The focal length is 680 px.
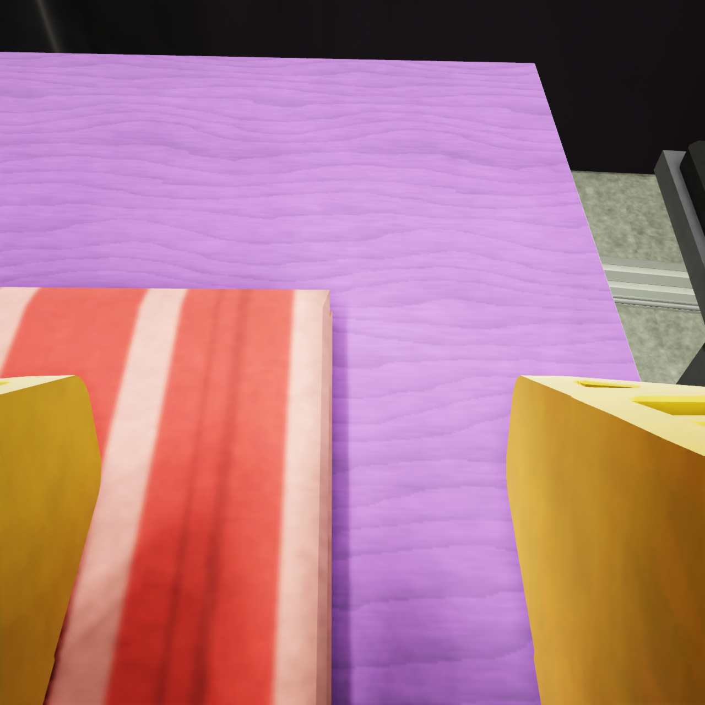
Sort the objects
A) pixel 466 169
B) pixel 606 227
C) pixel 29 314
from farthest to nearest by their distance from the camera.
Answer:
pixel 606 227 > pixel 466 169 > pixel 29 314

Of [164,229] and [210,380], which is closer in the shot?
[210,380]

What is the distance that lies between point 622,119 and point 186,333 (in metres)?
1.340

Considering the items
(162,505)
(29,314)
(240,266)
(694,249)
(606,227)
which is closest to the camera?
(162,505)

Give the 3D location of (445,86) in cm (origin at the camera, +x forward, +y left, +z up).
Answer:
(17.7, -2.4, 6.9)

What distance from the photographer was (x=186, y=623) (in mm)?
84

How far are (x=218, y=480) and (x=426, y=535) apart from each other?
0.104ft

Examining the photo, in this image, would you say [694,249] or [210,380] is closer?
[210,380]

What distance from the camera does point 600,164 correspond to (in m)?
1.349

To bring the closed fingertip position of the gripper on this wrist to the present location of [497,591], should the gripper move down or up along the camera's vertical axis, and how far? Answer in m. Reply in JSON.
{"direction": "down", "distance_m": 0.027}

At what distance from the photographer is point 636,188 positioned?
1.345 m

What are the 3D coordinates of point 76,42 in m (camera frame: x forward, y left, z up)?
(1.005, 0.406, 0.456)

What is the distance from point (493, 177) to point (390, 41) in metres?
1.224

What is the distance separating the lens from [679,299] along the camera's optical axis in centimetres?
113.5

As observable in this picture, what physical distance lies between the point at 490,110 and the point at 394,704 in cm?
13.7

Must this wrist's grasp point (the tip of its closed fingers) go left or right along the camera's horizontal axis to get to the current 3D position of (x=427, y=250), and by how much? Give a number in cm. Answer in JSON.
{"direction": "right", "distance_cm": 2.1}

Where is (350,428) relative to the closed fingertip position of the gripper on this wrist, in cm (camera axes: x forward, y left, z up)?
(3.3, -0.5, -0.5)

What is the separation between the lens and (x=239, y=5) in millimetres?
1104

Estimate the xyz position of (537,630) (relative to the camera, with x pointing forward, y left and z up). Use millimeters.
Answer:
(67, -18, -27)

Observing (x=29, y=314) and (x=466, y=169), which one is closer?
(x=29, y=314)

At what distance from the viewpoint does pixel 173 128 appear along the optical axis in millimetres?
162

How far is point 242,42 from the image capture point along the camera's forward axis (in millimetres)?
1153

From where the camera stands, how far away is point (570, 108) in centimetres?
125.2

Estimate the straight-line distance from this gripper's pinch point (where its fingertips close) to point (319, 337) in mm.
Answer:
35

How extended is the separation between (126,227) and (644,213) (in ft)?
4.352

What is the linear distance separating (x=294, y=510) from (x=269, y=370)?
0.080 feet

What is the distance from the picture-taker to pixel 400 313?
128 millimetres
